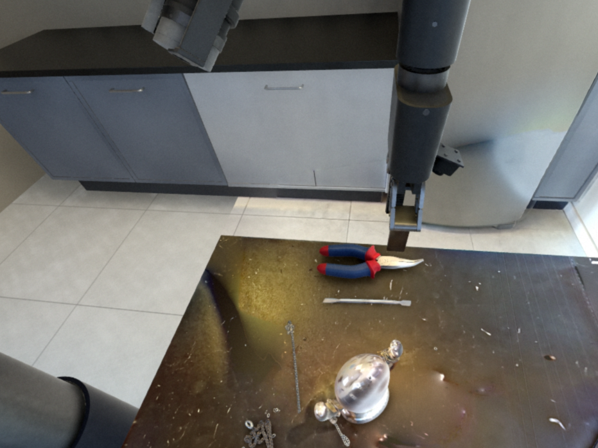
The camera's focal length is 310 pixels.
Looking through the camera, the spot at (416, 104) is about twenty-three centimetres away.
A string stretched from the spot at (471, 11) to the bent nose pliers near (371, 268) would measure ninety-five centimetres.
The camera is separated from the spot at (471, 11) by eighty-nine centimetres.
Between the spot at (313, 437) and the bent nose pliers near (371, 268), the one that lies farther from the camera is the bent nose pliers near (371, 268).
Along the camera's viewing axis, the spot at (333, 392) is thirty-nine centimetres out.
